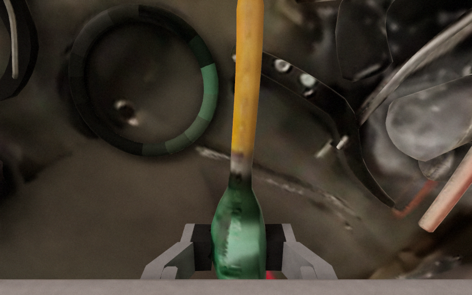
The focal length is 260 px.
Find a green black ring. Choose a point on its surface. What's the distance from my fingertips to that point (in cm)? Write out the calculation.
Where the fingertips would meet: at (238, 232), depth ≈ 14.7 cm
Green black ring: at (204, 117), depth ≈ 18.1 cm
Ahead = object depth − fingertip depth = 18.1 − 14.7 = 3.4 cm
Right of the fingertips ≈ -2.3 cm
Down from the fingertips ≈ -6.8 cm
Total distance = √(ahead² + right² + down²) = √(3.4² + (-2.3)² + (-6.8)²) = 7.9 cm
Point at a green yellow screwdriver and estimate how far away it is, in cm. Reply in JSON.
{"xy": [241, 241], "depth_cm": 12.0}
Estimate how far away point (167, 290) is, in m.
0.09
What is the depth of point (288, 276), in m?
0.13
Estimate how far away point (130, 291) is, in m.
0.09
